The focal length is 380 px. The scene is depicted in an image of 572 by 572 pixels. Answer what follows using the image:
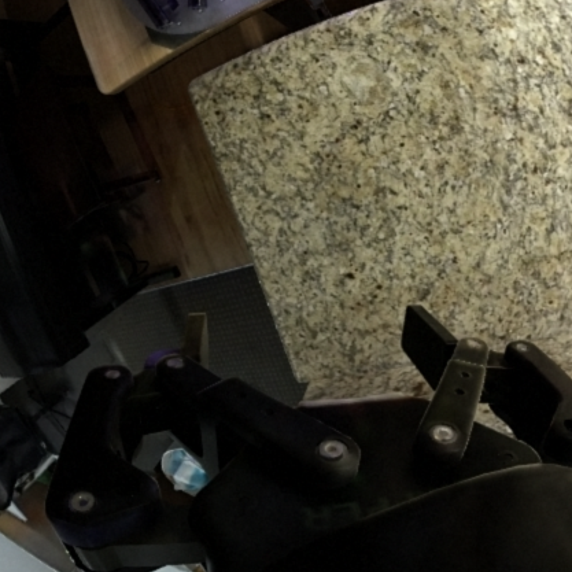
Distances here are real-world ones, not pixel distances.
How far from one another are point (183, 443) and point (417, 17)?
18.62 inches

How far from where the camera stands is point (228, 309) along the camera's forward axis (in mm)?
1645

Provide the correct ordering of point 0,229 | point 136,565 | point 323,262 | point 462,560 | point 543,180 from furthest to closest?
point 0,229, point 323,262, point 543,180, point 136,565, point 462,560

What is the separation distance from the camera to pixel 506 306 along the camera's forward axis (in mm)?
460

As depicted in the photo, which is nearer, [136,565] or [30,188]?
[136,565]

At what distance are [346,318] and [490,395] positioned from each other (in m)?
0.416

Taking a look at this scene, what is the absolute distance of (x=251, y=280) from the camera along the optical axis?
1554mm

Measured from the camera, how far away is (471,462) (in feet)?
0.243

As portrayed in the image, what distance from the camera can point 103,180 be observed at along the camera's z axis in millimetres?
1565

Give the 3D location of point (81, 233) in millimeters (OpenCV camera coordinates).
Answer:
(-951, -240, 1593)

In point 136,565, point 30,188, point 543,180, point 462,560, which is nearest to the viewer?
point 462,560

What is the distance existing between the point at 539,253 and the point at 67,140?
1288 millimetres

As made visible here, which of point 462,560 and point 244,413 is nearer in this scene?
point 462,560

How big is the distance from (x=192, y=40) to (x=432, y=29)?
351mm

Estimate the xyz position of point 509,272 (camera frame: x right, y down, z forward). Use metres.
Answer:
(0.293, -0.015, 0.442)

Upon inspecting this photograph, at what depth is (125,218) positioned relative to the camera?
161.3 centimetres

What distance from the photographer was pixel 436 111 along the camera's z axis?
0.393 m

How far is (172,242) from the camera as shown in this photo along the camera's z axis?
5.216 ft

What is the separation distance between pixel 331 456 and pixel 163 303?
177.3 centimetres

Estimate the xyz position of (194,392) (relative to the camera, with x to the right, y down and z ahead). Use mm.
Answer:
(-23, 28, 94)

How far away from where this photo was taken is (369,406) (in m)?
0.096

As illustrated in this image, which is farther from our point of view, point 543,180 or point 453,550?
point 543,180

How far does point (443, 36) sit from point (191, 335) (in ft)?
1.431
